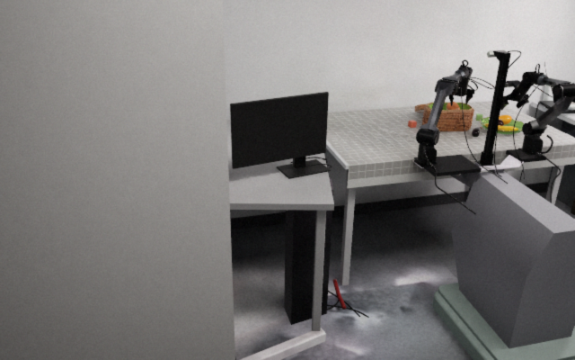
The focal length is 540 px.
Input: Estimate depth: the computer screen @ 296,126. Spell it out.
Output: two hundred forty-two centimetres
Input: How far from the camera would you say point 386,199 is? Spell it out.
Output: three hundred seventy-five centimetres
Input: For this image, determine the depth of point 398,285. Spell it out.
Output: two hundred ninety-eight centimetres
